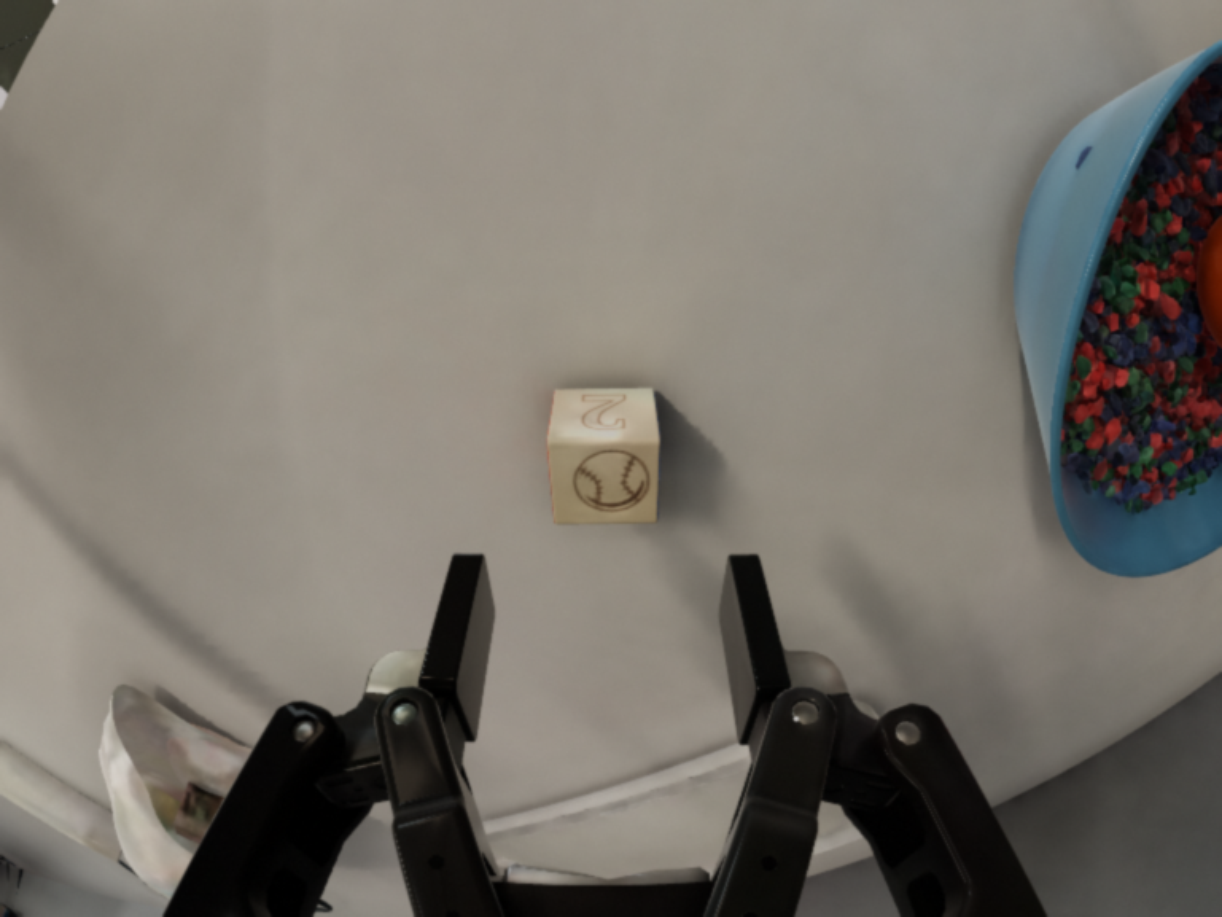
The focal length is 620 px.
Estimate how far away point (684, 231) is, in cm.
16.0
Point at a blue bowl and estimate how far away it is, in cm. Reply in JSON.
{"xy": [1063, 282], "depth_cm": 10.8}
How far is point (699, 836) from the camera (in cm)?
37.5
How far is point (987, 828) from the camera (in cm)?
7.3
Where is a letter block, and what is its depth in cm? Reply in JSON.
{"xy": [597, 437], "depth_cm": 16.3}
